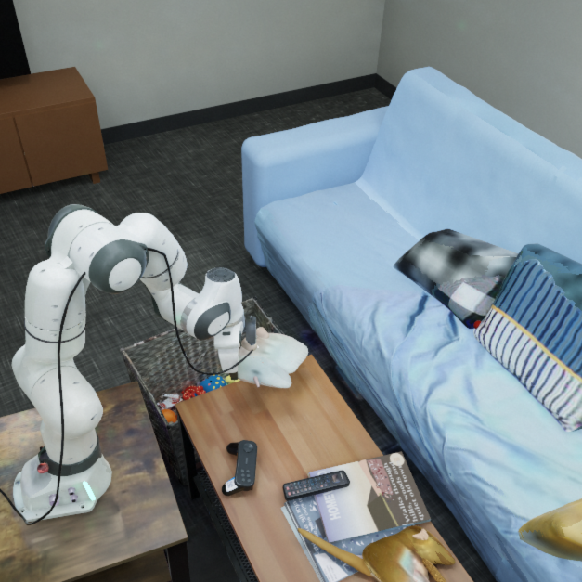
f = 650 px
Q1. is the camera less than 2.7 metres away from the magazine at column 387, row 502
A1. yes

Q2. What's the depth of the black remote control at column 315, row 483 in this frame?
A2. I'd say 1.67 metres.

Q3. Which of the surface at column 122, row 381 and the checked cushion at column 460, row 269 is at the greater distance from the camera?
A3. The surface at column 122, row 381 is farther.

